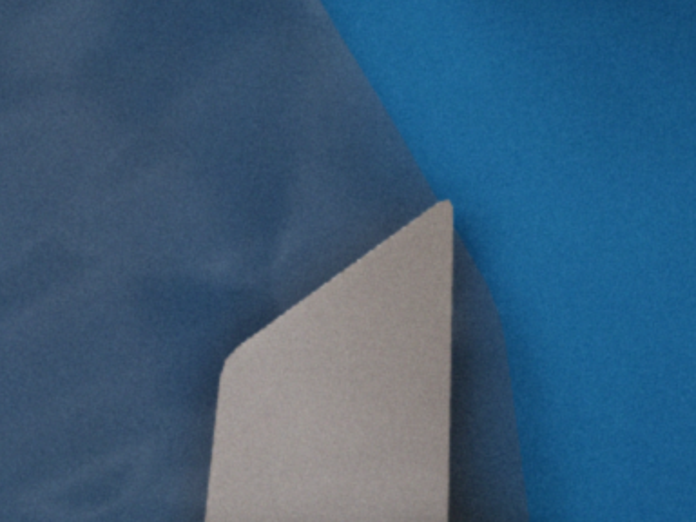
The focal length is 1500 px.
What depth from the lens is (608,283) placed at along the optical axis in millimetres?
127

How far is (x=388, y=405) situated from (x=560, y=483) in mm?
16

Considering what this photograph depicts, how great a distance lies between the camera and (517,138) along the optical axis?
0.13 m

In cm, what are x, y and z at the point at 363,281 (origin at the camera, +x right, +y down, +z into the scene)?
(0.1, 0.2, 12.4)

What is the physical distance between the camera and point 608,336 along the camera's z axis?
12.6 centimetres

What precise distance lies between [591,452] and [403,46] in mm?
39

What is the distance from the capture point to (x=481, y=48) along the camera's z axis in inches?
5.24

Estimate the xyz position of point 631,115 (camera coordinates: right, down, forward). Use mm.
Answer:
(25, -13, 131)

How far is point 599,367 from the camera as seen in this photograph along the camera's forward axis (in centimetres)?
12.5

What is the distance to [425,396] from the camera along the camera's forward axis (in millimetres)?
121

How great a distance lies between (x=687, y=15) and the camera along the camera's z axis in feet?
0.44

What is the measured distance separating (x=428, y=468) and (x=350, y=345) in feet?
0.04

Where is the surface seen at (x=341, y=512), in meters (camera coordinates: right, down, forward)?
(0.000, 0.020, 0.119)

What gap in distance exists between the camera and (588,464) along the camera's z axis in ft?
0.40

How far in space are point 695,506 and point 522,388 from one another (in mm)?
17

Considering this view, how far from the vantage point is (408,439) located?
12.0cm
